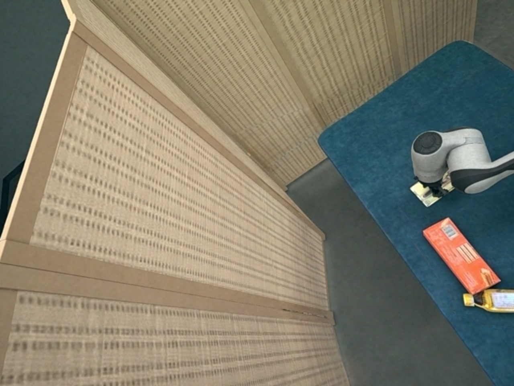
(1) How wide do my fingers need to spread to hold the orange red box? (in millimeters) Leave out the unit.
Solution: 92
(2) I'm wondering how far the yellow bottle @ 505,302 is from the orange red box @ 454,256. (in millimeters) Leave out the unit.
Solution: 169
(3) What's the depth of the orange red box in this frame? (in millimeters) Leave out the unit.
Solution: 1004
